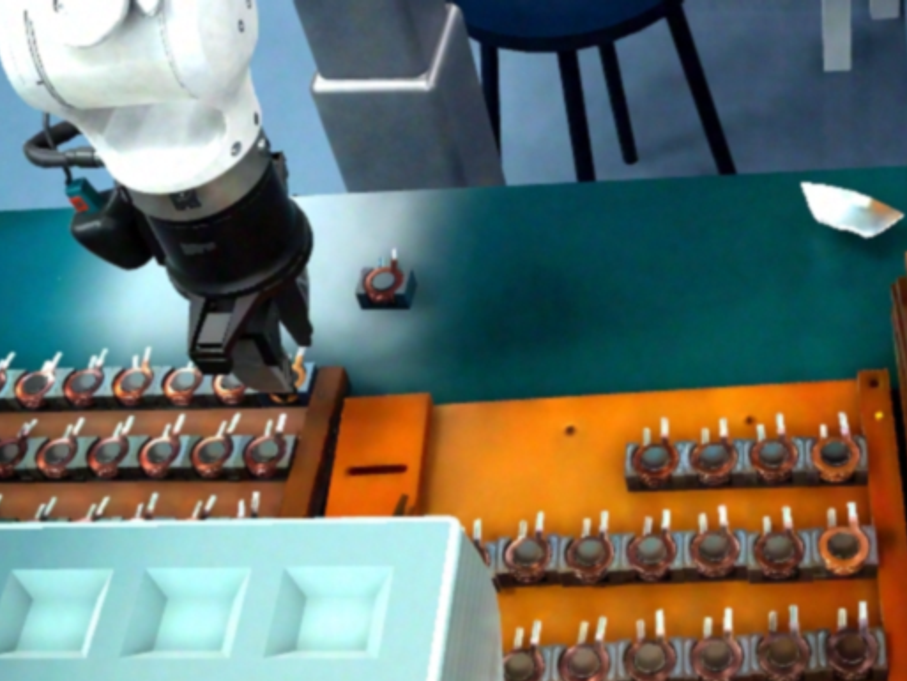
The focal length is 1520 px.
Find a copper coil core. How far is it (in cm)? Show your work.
Location: (649, 561)
Opposite edges: (620, 548), (682, 546)
Apparent size = sqrt((682 - 620)^2 + (548 - 546)^2) = 62 px
True size ≈ 3.2 cm
Depth = focal length * true size / apparent size = 1520 * 3.2 / 62 = 78.5 cm
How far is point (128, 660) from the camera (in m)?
0.494
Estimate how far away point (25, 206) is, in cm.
225.6
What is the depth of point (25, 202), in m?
2.261
